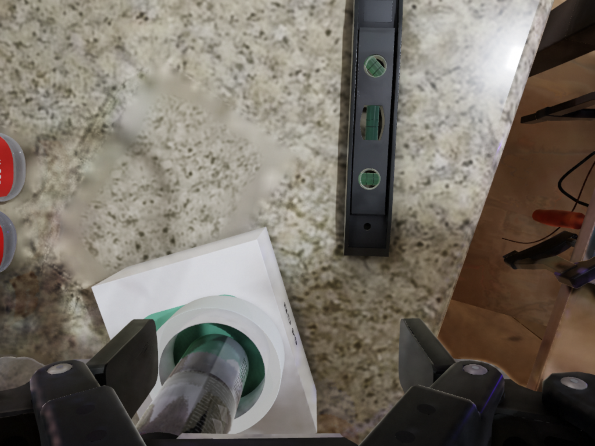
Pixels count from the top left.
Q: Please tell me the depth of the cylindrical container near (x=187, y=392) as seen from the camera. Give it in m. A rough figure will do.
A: 0.25
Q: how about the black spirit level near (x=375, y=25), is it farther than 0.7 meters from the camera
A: no
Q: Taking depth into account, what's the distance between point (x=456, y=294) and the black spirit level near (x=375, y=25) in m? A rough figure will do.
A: 1.06
